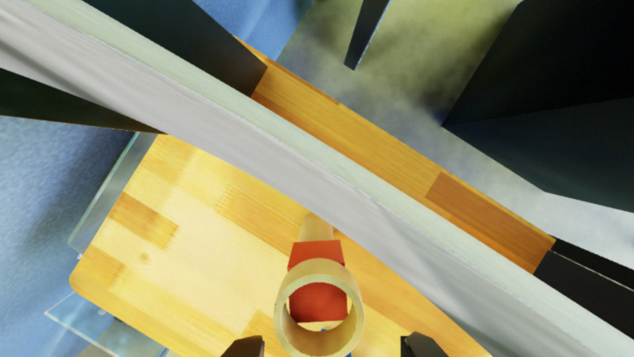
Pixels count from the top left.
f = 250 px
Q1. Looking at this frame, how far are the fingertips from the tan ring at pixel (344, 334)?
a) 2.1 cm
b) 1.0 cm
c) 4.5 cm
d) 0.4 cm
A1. a

